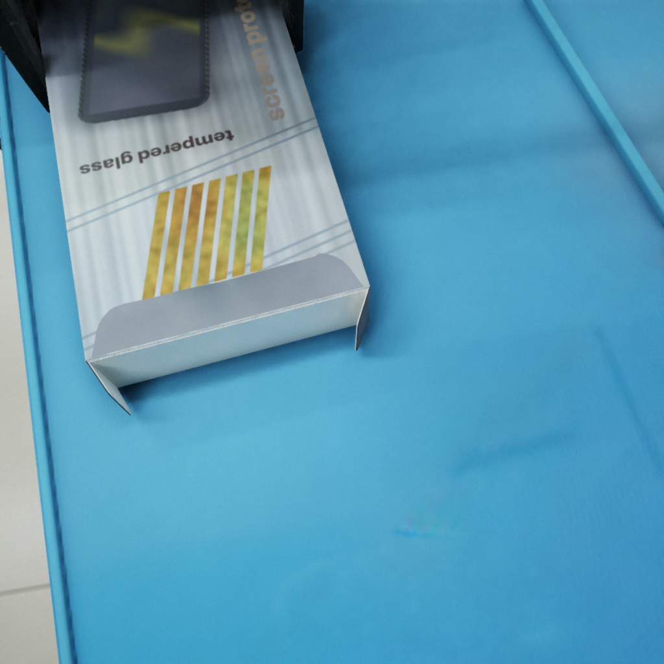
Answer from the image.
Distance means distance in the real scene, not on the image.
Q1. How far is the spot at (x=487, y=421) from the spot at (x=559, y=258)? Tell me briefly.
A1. Approximately 0.061 m.

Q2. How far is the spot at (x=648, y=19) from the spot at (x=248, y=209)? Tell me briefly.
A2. Approximately 0.173 m.

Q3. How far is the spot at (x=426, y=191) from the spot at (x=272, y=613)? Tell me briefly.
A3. Approximately 0.141 m.

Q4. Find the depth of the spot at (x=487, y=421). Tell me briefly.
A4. 0.206 m or so.

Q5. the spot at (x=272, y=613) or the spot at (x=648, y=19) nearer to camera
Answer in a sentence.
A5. The spot at (x=272, y=613) sits closer.

